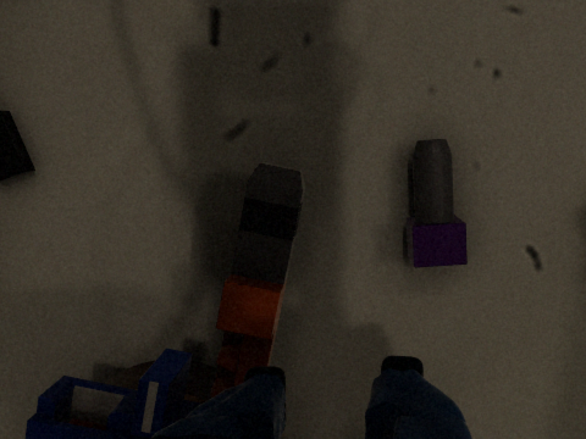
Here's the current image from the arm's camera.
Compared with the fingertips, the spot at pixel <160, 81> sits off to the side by 70 mm left.
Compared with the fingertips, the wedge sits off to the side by 131 mm left.
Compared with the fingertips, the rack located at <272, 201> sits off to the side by 21 mm left.
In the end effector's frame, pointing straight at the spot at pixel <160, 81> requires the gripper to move up.
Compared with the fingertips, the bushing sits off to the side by 34 mm right.
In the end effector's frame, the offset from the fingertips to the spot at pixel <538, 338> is 85 mm right, 12 mm down and 83 mm forward.
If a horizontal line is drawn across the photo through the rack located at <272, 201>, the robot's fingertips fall below it.
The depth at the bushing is 187 mm.
